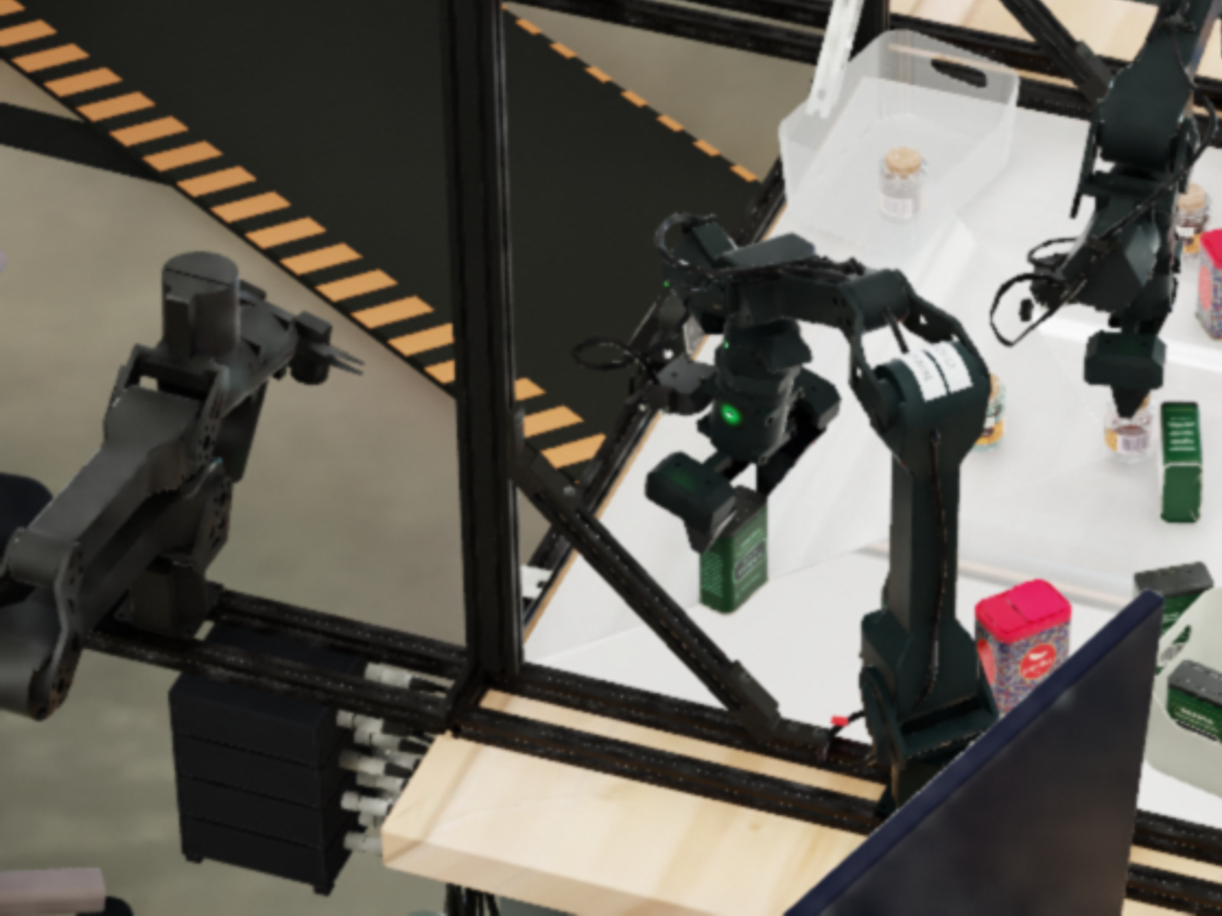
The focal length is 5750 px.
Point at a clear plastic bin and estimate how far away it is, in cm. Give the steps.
Location: (844, 114)
Endpoints: (808, 224), (985, 58)
Size in pixels = sqrt((985 - 808)^2 + (224 - 58)^2) = 243 px
Physical size: about 21.5 cm
Distance = focal length * physical size / size in pixels = 5750 * 21.5 / 243 = 508.7 cm
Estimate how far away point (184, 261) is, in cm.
428.3
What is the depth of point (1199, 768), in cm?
423.6
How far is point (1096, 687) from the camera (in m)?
3.516
